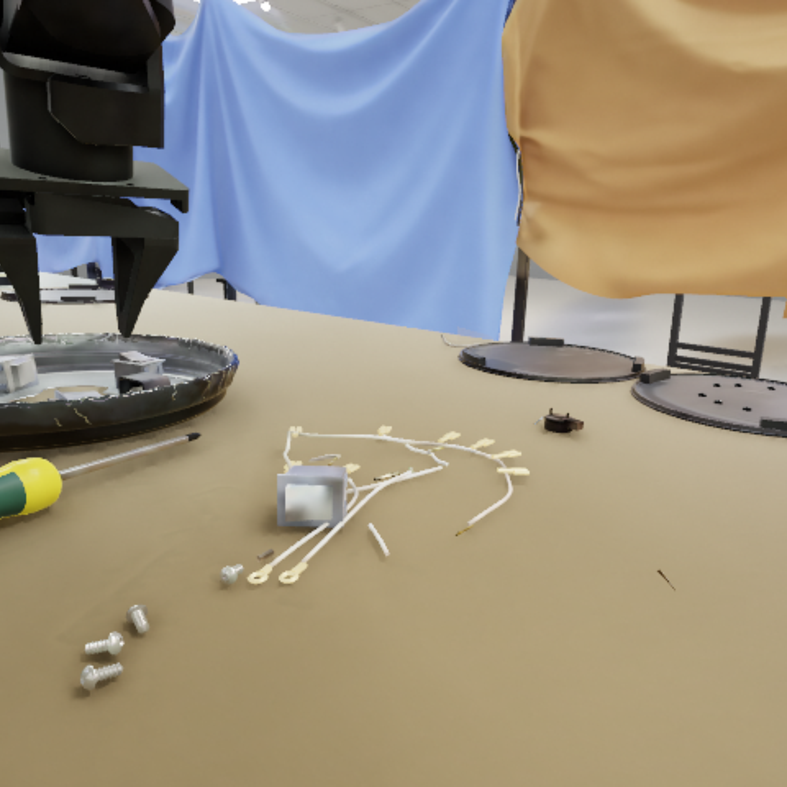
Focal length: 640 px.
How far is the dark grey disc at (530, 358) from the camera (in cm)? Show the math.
Real span ≈ 19.4 cm
Edge pixels: (459, 354), (644, 365)
Apparent span = √((644 − 459)² + (365 − 354)²) = 185 px
Depth = focal length × real span ÷ apparent span = 640 × 19.4 ÷ 185 = 67.1 cm
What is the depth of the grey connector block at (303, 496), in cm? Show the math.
Real span ≈ 3.1 cm
Edge pixels: (277, 496), (345, 496)
Apparent span = 345 − 277 = 68 px
Depth = focal length × real span ÷ apparent span = 640 × 3.1 ÷ 68 = 29.2 cm
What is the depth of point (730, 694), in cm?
20.3
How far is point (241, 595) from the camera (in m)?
0.242
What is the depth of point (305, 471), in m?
0.305
